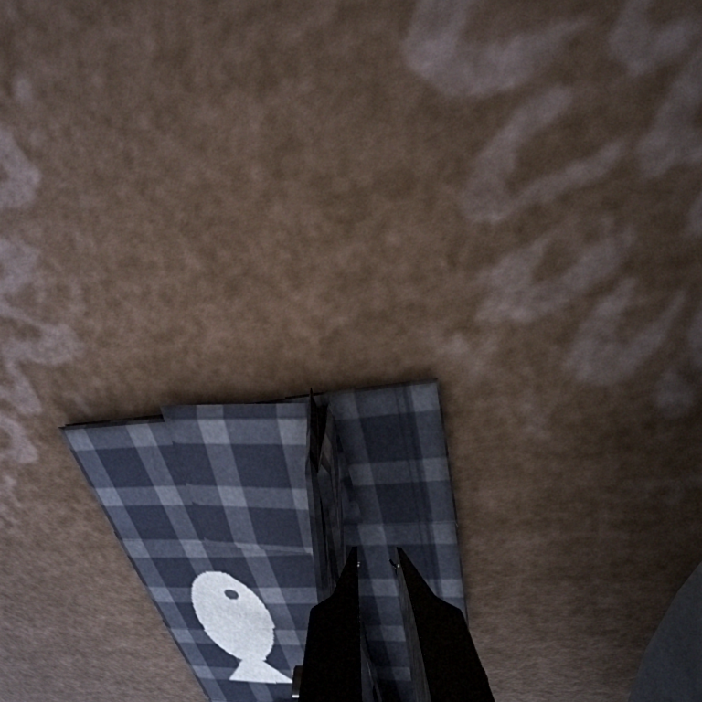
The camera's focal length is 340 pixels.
Input: So how far away from us is pixel (526, 330) in this picture? Tell me briefly.
Output: Looking through the camera, pixel (526, 330) is about 141 millimeters away.
Input: Report the depth value at pixel (520, 423). Tell me briefly.
Output: The camera is separated from pixel (520, 423) by 156 millimeters.
Input: In terms of distance from the camera, does pixel (629, 215) exceed pixel (88, 456)? (Y/N)
Output: N.
Input: Estimate how far pixel (318, 395) lies from pixel (629, 215) in the physical scene. Tell me briefly.
Output: Taking depth into account, pixel (629, 215) and pixel (318, 395) are 136 millimeters apart.
Input: what is distance of pixel (637, 499) to the camera
Tell me briefly.
Output: From the lens, pixel (637, 499) is about 161 millimeters away.
Input: Estimate how far from the lens pixel (577, 185) is. Tell me briefly.
Output: In camera coordinates, pixel (577, 185) has a depth of 120 millimeters.
Input: Checking: how far is pixel (318, 395) from my camera right now? Tell me briefly.
Output: From the viewpoint of this photo, pixel (318, 395) is 156 millimeters away.
Input: How far is pixel (526, 330) located from pixel (637, 499)? Tell me briefly.
Output: As the crow flies, pixel (526, 330) to pixel (637, 499) is 102 millimeters.
